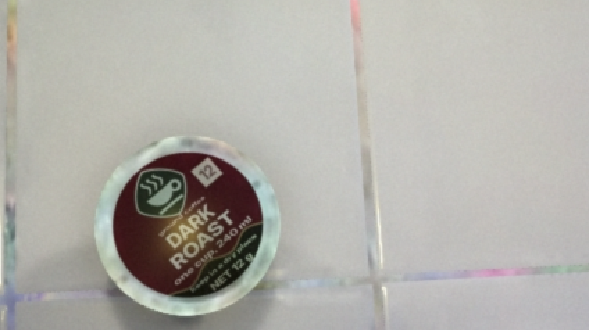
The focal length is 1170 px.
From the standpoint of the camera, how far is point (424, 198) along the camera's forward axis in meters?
0.378

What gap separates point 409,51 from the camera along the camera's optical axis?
390 mm

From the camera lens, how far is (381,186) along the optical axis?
0.378 metres

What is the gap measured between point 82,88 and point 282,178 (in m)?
0.070

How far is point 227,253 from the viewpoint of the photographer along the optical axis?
0.322m

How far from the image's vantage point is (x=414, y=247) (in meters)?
0.374

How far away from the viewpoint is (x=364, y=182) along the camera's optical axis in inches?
14.91

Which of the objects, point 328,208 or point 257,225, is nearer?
point 257,225

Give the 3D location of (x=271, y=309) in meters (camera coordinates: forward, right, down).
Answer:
(0.366, -0.007, 0.045)

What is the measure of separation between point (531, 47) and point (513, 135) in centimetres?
3.2

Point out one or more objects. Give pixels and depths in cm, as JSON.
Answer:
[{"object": "small white container", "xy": [199, 253], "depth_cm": 32.1}]

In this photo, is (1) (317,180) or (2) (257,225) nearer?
(2) (257,225)

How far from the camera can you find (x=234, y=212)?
1.065ft

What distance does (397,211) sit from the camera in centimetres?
37.7

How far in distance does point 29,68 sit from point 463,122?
0.141m

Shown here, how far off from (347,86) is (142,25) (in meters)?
0.070

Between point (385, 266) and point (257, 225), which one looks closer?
point (257, 225)

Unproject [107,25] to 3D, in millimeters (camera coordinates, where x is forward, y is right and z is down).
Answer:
(384, -61, -45)
